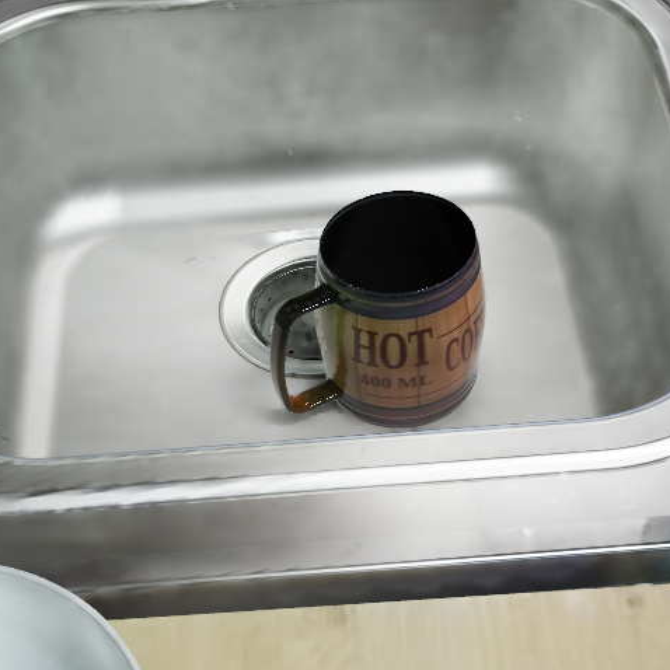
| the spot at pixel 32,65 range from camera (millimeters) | 965 |
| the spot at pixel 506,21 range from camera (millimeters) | 974 |
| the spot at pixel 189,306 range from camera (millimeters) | 993 |
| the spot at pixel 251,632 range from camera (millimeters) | 650 |
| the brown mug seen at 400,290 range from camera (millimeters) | 959 |
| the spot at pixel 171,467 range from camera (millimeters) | 711 |
